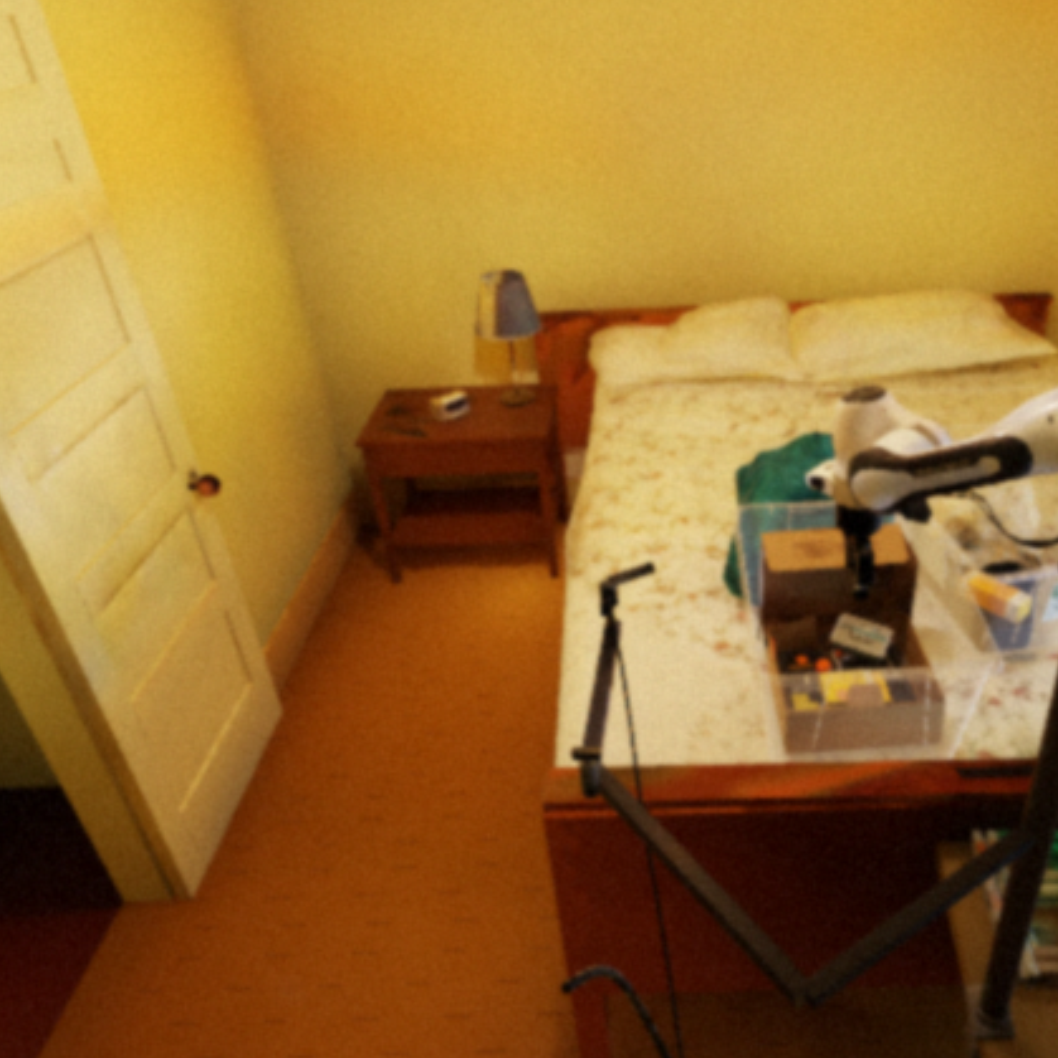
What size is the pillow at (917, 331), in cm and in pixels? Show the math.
True size ≈ 75.3 cm
Opposite edges: (790, 346), (1015, 321)
Apparent size = √((1015 - 790)² + (346 - 321)²) = 226 px
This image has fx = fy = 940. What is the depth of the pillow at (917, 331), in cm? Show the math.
Depth = focal length · true size / apparent size = 940 · 75.3 / 226 = 313.2 cm
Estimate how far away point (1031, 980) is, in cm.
130.4
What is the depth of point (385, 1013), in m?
2.093
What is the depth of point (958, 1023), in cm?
202.2
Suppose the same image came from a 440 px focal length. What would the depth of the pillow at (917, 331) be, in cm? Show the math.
Depth = focal length · true size / apparent size = 440 · 75.3 / 226 = 146.6 cm
